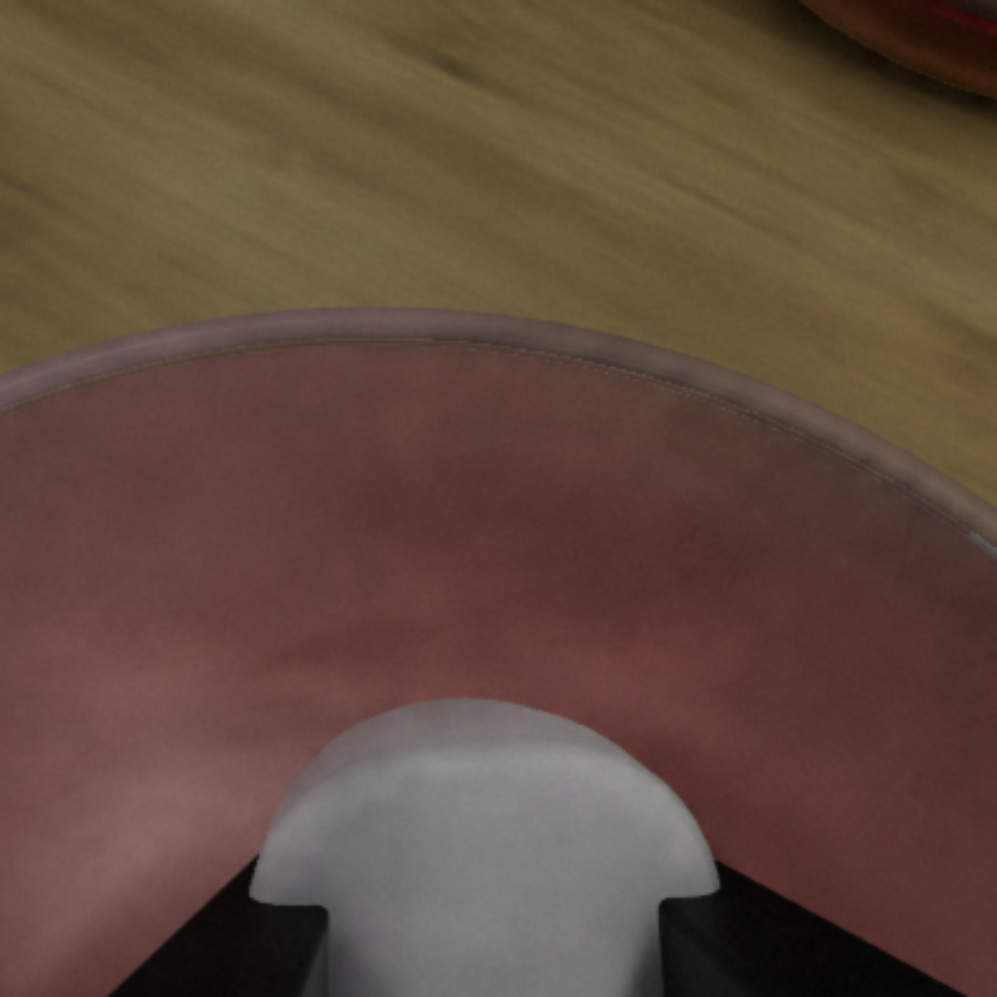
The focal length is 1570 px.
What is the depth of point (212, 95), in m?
0.22
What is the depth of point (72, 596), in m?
0.14
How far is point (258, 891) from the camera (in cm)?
9.4
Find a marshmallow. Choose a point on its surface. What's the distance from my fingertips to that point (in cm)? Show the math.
Where the fingertips would meet: at (463, 914), depth ≈ 11.0 cm
Marshmallow: at (509, 825), depth ≈ 9.4 cm
Ahead = object depth − fingertip depth = 9.4 − 11.0 = -1.6 cm
Right of the fingertips ≈ 0.2 cm
Down from the fingertips ≈ -1.0 cm
Distance = √(ahead² + right² + down²) = √((-1.6)² + 0.2² + (-1.0)²) = 1.9 cm
